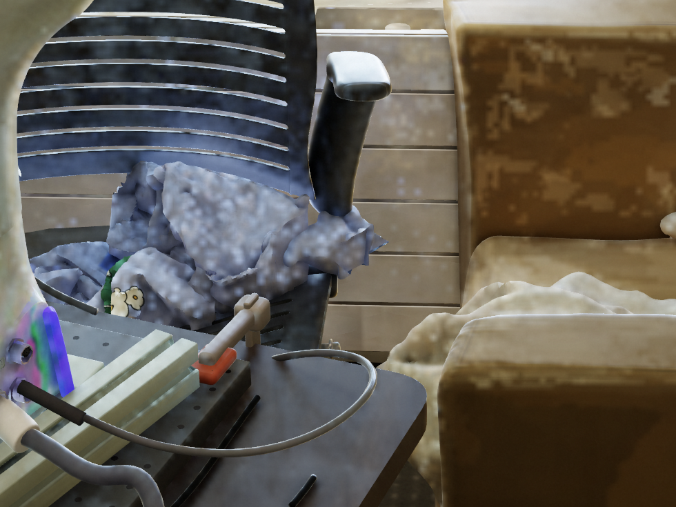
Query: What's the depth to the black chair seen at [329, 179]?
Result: 217 centimetres.
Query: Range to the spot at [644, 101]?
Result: 227 centimetres.
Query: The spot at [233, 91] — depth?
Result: 242 centimetres.
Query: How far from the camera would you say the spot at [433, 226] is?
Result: 249 centimetres.
